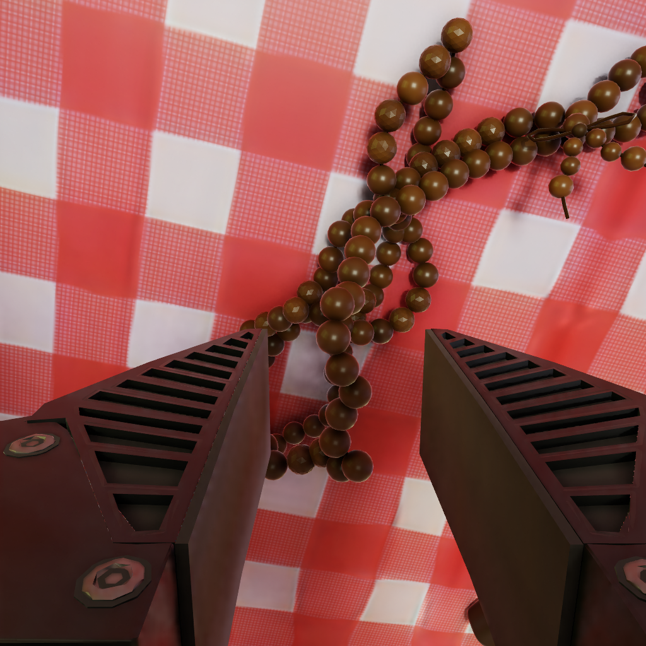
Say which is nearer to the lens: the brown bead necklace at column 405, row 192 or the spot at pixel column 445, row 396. That would be the spot at pixel column 445, row 396.
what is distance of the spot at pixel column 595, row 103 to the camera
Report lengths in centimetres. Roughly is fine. Around 14 cm.
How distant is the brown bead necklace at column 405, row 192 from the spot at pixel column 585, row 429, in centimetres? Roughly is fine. Best guess: 9 cm.
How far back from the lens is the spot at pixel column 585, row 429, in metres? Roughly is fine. I'd estimate 0.06 m.
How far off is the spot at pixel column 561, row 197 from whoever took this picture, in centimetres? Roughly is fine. Around 14 cm.
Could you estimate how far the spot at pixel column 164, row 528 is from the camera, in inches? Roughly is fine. Depth: 2 in.
